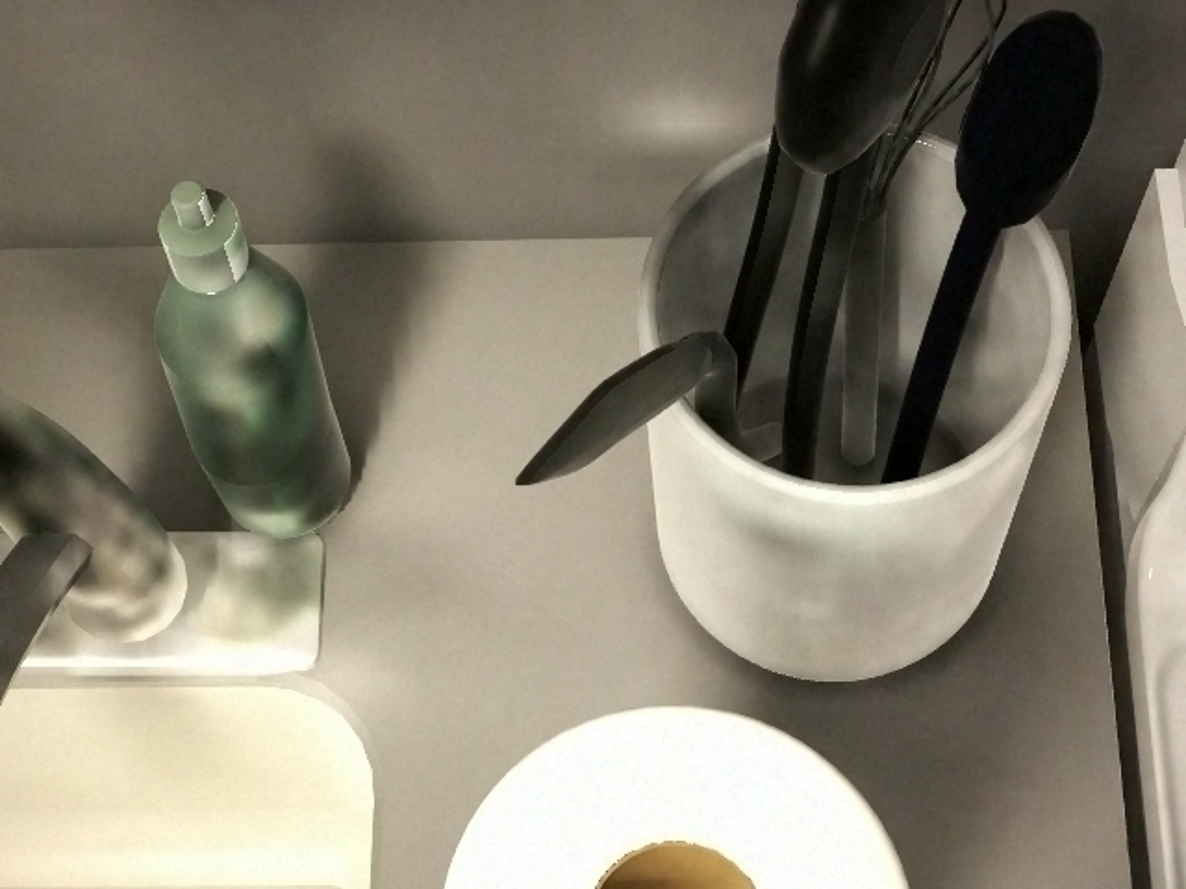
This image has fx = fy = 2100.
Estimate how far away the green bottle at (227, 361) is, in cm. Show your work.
Actual size ~ 4.9 cm
Opposite edges: (167, 378), (314, 337)
Apparent size = sqrt((314 - 167)**2 + (378 - 337)**2) = 153 px
Depth = focal length * actual size / apparent size = 2100 * 4.9 / 153 = 67.3 cm
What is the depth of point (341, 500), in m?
0.769
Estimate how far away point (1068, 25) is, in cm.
54.7
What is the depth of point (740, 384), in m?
0.690
